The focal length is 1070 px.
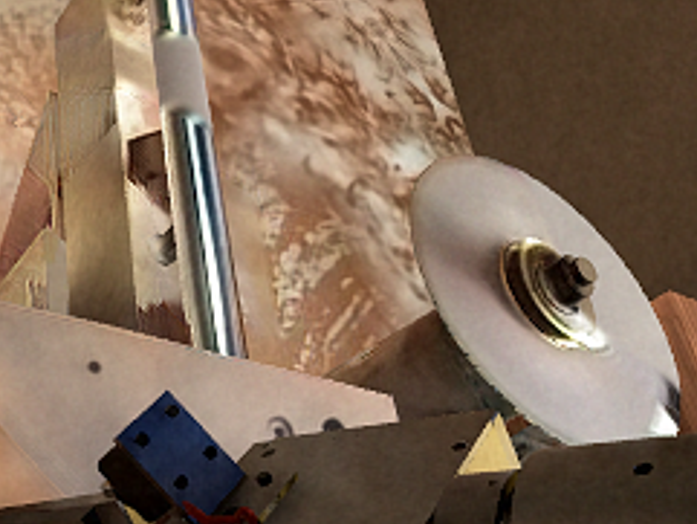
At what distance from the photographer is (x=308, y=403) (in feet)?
2.068

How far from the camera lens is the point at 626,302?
0.883 metres

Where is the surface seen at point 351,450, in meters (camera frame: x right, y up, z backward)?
(0.001, -0.053, -0.303)

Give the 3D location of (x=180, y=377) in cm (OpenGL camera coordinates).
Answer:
(-9.1, -6.3, -57.4)

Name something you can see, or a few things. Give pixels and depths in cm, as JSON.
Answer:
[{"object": "round saw blade", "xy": [548, 290], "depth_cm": 79.0}, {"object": "chrome rod", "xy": [201, 204], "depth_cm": 79.2}]

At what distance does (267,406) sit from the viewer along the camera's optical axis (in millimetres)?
606

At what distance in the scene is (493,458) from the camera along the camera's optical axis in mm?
287

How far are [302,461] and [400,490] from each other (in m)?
0.046

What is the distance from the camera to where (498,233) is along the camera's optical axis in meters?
0.811

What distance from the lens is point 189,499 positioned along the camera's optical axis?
287 millimetres

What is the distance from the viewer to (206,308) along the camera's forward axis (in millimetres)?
738

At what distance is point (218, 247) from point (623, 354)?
30.8 centimetres

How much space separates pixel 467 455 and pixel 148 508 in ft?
0.288

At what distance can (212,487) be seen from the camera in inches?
11.61
